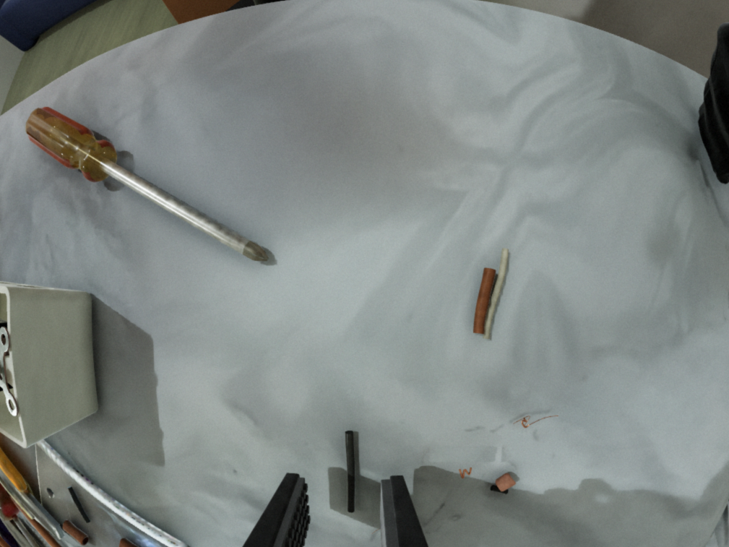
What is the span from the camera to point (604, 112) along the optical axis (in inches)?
4.74

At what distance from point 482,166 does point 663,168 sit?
11.2cm

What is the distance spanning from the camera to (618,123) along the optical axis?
0.120 metres

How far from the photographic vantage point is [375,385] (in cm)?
11.5

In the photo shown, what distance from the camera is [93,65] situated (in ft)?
0.403

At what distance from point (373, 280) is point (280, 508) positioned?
0.080 metres

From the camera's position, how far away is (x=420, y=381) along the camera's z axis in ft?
0.377

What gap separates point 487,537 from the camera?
0.111 meters

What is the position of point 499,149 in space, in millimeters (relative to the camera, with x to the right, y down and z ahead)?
(54, -49, 119)

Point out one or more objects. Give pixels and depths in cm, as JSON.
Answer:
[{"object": "white offcut", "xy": [487, 323], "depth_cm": 11.3}, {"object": "brown offcut", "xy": [488, 277], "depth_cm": 11.2}, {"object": "black offcut", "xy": [350, 482], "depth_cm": 11.0}]

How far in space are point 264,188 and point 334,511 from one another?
0.431 ft

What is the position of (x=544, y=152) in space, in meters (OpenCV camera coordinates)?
(0.075, -0.050, 0.119)

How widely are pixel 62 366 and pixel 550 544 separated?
23.9 centimetres

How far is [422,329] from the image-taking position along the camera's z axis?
116 millimetres

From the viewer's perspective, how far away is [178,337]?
0.380ft
